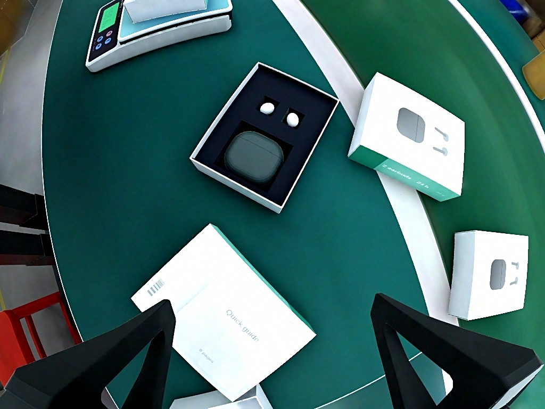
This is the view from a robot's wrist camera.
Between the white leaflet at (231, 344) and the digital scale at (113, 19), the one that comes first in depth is the white leaflet.
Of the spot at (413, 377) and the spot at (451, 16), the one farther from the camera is the spot at (451, 16).
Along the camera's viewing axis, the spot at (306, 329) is 0.189 m out.
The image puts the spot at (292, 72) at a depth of 0.269 m.
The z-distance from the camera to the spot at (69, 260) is 0.219 m.
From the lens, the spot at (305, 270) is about 0.233 m away.
